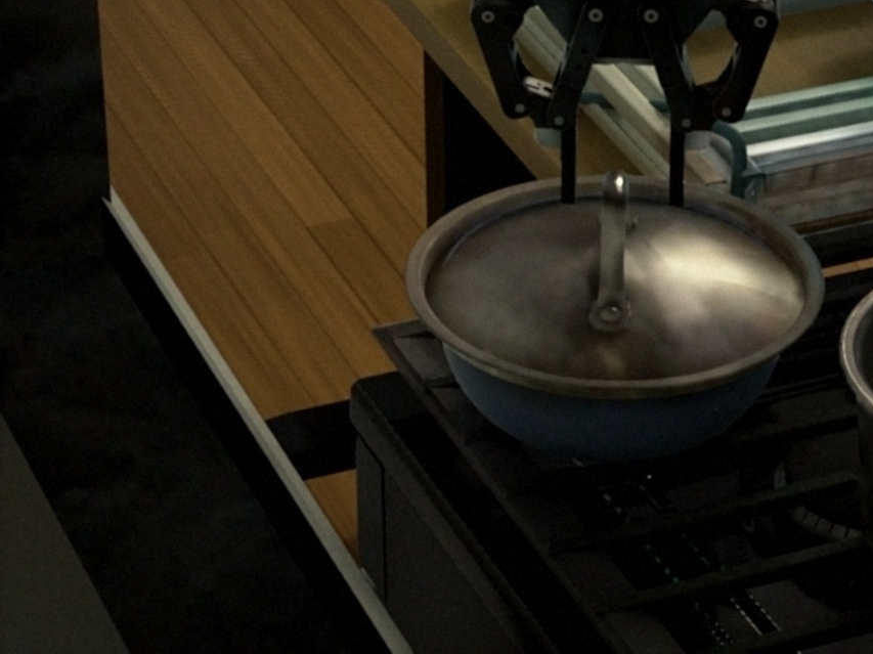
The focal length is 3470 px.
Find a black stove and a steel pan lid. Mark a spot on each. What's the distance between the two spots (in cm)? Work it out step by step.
Black stove: at (588, 576), depth ≈ 153.4 cm
Steel pan lid: at (536, 301), depth ≈ 159.1 cm
Offset in the image plane ≈ 12.1 cm
Depth offset = 159.1 − 153.4 = 5.7 cm
Total distance = √(offset in the image plane² + depth offset²) = √(12.1² + 5.7²) = 13.4 cm
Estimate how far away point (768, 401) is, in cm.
175.7
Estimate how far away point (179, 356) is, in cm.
175.4
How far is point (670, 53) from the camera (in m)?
1.556
